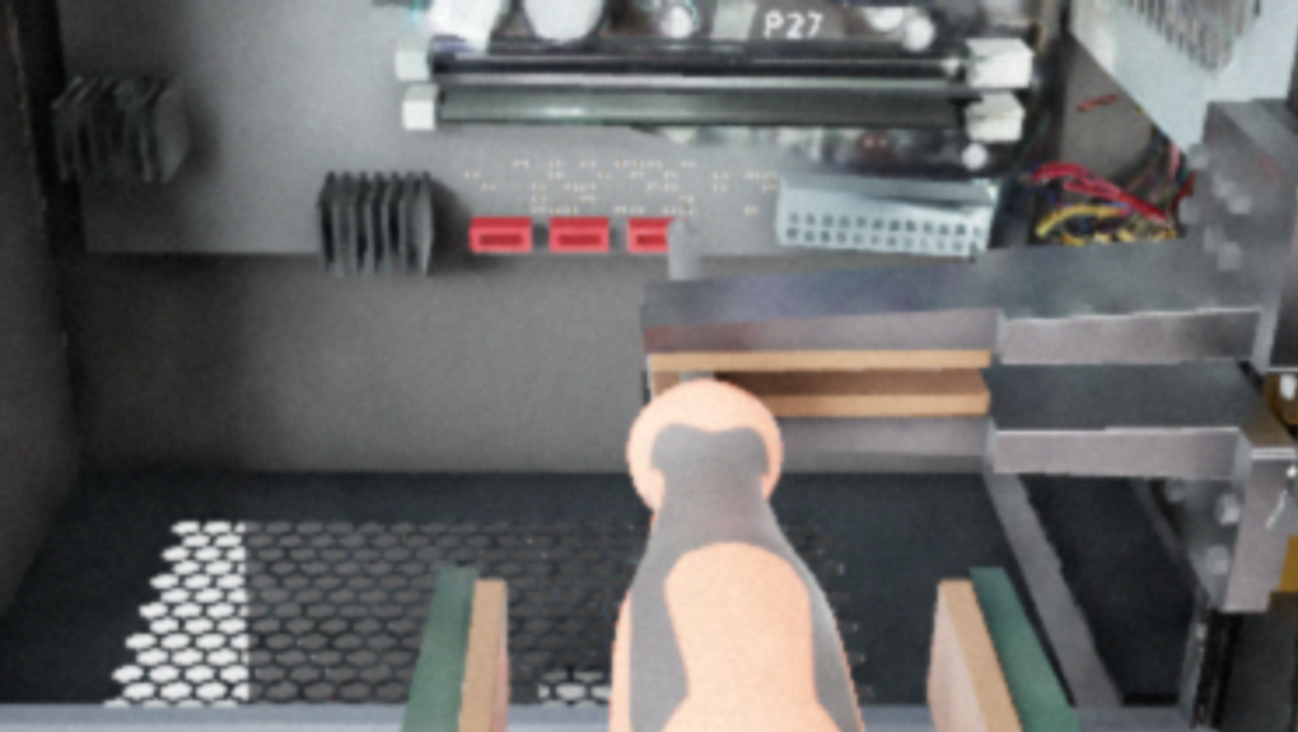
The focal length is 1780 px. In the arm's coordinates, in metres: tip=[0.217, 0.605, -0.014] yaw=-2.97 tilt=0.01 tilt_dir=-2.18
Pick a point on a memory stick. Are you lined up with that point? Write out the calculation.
Memory stick: pixel (673, 110)
Where the gripper would land: (695, 433)
Gap right in the picture ~ 0.007 m
Gap up in the picture ~ -0.020 m (measured parallel to the ground, though from here the point appears above the landing spot)
Picture right, in the arm's axes = (cos(yaw), sin(yaw)) = (cos(-2.97), sin(-2.97)) = (-0.985, -0.171)
Picture up, in the arm's axes = (-sin(yaw), cos(yaw)) = (0.171, -0.985)
Move = gap right * picture right + gap up * picture up = 0.007 * (-0.985, -0.171) + (-0.020) * (0.171, -0.985) = (-0.010, 0.019) m
Target = tip + move = (0.217, 0.605) + (-0.010, 0.019) = (0.207, 0.624) m
Length of the move = sqrt((-0.010)**2 + 0.019**2) = 0.021 m
Lined up (within 0.02 m)? 0.021 >= 0.02, so no
